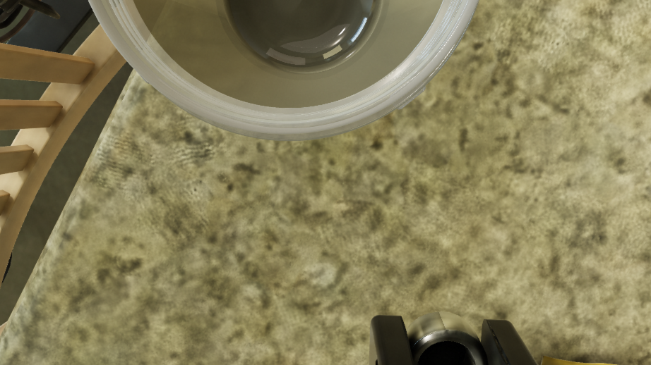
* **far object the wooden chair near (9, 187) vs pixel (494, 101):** the wooden chair near (9, 187)
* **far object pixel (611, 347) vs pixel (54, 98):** pixel (54, 98)
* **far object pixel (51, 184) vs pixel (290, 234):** pixel (51, 184)
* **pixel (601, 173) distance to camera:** 318 millimetres
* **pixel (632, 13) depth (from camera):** 306 millimetres
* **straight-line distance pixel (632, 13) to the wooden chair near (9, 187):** 493 millimetres
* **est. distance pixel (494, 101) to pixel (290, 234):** 118 millimetres
